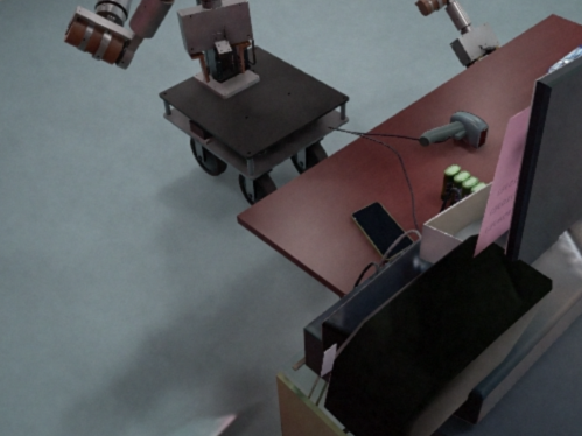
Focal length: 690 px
<question>Tell me: the black checkout equipment located at 439,339 or the grey barcode scanner located at 477,136, which is nearer the camera? Return JSON.</question>
<answer>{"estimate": "black checkout equipment"}</answer>
<question>Is it the spot at 226,178 or the black monitor located at 552,183 that's farther from the camera? Return JSON.</question>
<answer>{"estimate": "spot at 226,178"}</answer>
<question>Distance of the spot at 182,344 from the lens? Answer in centimetres. Return JSON.</question>
<answer>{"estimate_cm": 217}</answer>
<question>What's the depth of the spot at 475,241 in this frame? Answer in centimetres. Return JSON.</question>
<answer>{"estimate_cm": 94}</answer>
<question>Which one's further back, the spot at 562,313 or the spot at 249,347? Return JSON.</question>
<answer>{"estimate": "spot at 249,347"}</answer>
<question>The spot at 12,317 — depth? Answer in centimetres. Return JSON.</question>
<answer>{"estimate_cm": 227}</answer>
